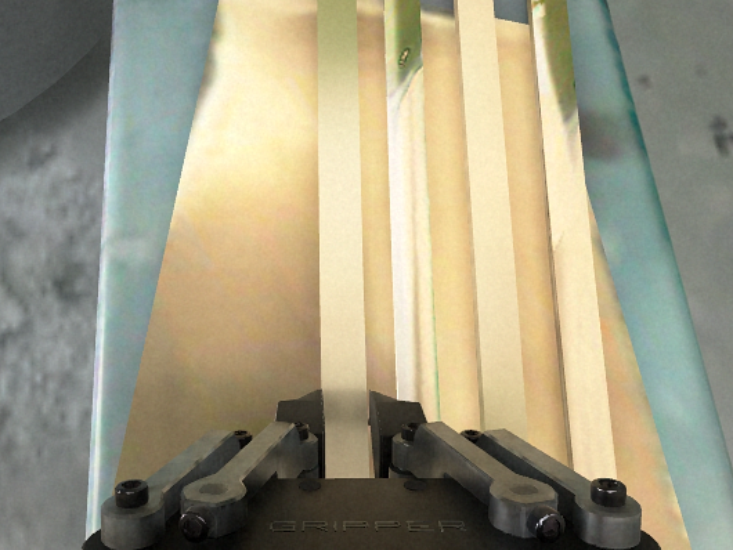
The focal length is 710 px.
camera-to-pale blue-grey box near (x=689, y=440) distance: 253 millimeters
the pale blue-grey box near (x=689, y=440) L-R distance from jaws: right 123 millimeters
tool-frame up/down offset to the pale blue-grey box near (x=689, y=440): down 22 millimeters
